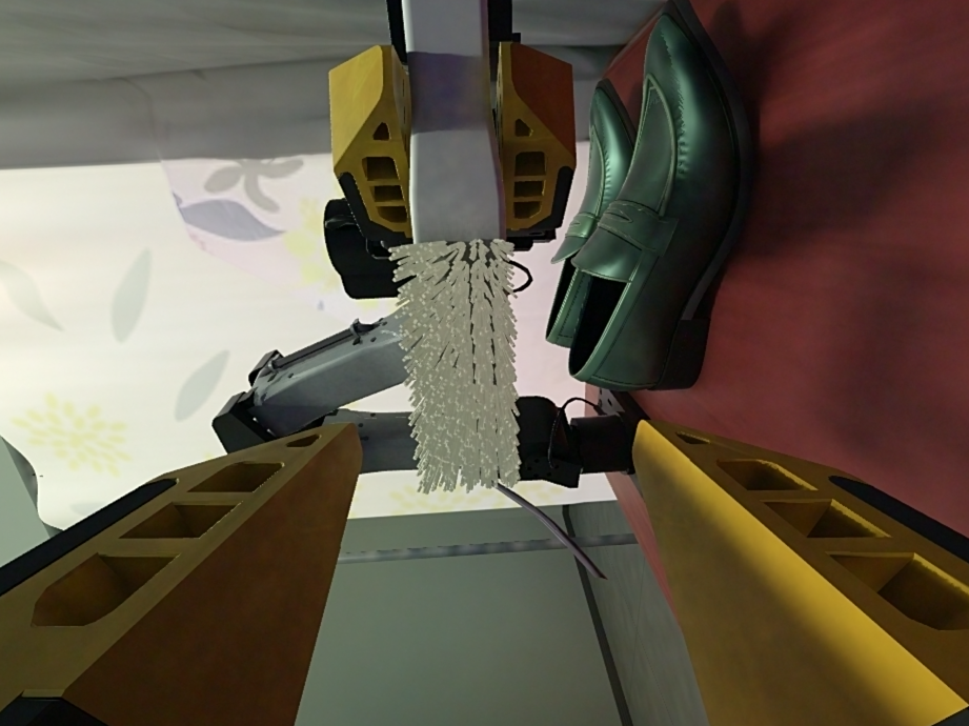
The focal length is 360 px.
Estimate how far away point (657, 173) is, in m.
0.257
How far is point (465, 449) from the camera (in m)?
0.127
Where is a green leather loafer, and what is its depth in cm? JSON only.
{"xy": [643, 313], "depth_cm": 27.6}
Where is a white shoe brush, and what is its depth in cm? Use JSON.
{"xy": [475, 411], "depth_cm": 12.1}
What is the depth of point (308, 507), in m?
0.071
